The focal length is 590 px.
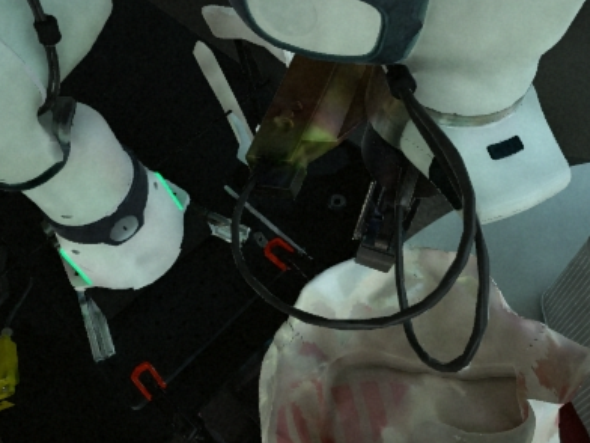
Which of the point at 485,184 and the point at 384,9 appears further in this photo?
the point at 485,184

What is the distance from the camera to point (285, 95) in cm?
38.9

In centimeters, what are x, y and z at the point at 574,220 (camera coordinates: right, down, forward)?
(33.3, -0.2, 75.7)

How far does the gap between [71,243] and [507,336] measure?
18.07 inches

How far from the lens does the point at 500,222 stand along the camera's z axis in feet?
2.52

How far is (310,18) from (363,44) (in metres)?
0.03

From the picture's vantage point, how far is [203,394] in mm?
703

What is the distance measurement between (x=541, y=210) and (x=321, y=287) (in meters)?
0.34

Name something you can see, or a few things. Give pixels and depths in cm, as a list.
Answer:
- stop switch [0,377]: 67.9 cm

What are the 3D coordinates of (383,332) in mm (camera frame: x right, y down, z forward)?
(86, 110, 611)

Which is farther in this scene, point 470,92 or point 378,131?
point 378,131

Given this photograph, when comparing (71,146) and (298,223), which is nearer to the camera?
(71,146)

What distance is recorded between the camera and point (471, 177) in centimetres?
33.4

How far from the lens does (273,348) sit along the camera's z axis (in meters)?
0.58

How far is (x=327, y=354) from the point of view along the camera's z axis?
60.9cm

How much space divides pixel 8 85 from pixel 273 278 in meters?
0.40

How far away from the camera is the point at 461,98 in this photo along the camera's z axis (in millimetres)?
320

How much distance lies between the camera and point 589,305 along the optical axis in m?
0.58
